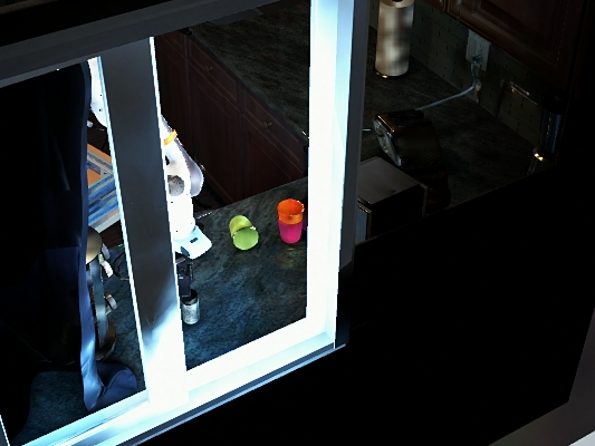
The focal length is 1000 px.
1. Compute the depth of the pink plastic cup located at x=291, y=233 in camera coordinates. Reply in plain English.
The pink plastic cup located at x=291, y=233 lies at roughly 2.88 m from the camera.
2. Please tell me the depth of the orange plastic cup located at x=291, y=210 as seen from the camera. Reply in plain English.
The orange plastic cup located at x=291, y=210 lies at roughly 2.91 m from the camera.
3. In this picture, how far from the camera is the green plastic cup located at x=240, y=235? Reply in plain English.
The green plastic cup located at x=240, y=235 sits 2.94 m from the camera.
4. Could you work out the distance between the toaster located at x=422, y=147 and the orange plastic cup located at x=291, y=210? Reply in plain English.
Measured point to point, the toaster located at x=422, y=147 and the orange plastic cup located at x=291, y=210 are 0.49 m apart.
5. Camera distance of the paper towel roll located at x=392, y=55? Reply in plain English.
The paper towel roll located at x=392, y=55 sits 3.57 m from the camera.
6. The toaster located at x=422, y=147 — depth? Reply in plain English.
The distance between the camera and the toaster located at x=422, y=147 comes out to 3.12 m.
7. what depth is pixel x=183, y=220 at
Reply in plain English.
The distance between the camera and pixel x=183, y=220 comes out to 2.42 m.
